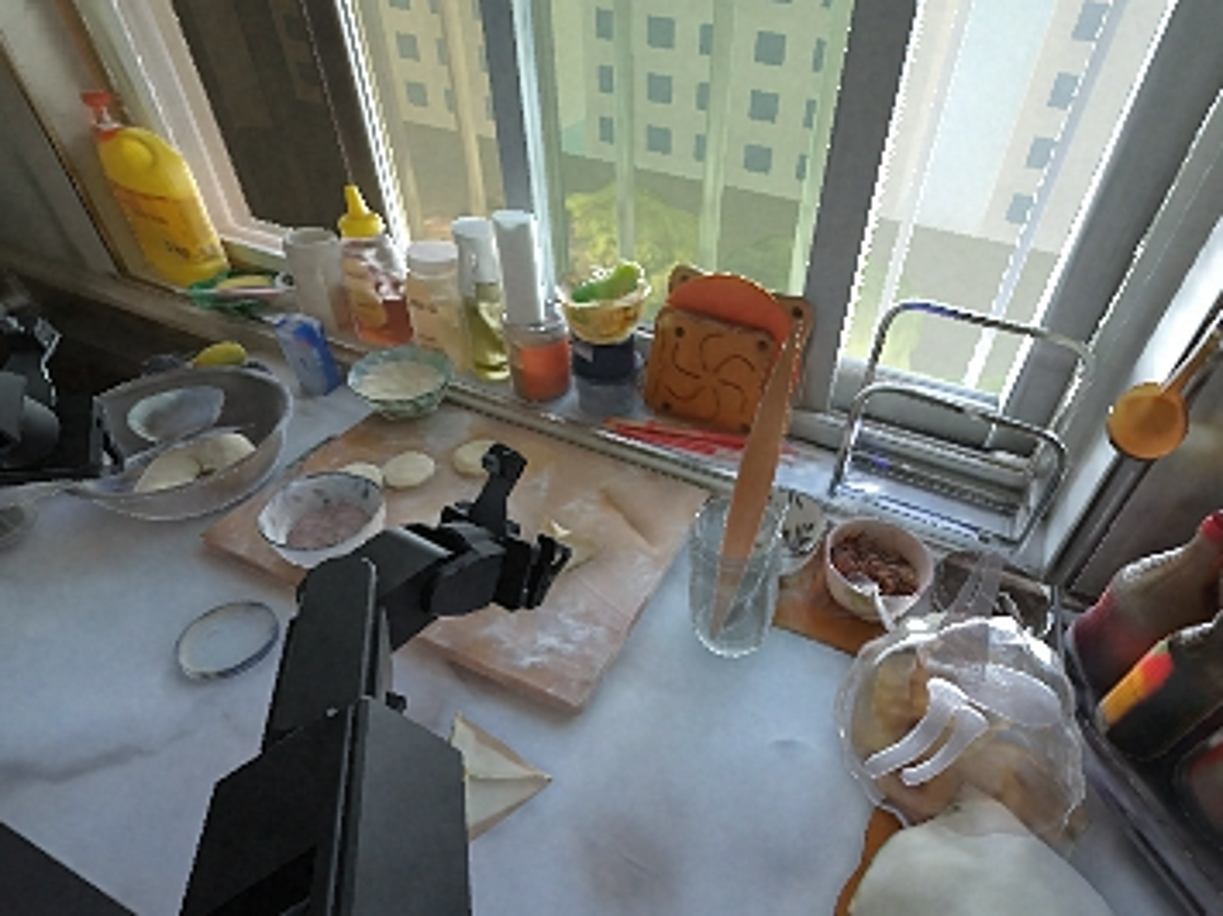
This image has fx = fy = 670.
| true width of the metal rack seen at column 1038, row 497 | 21.0 centimeters |
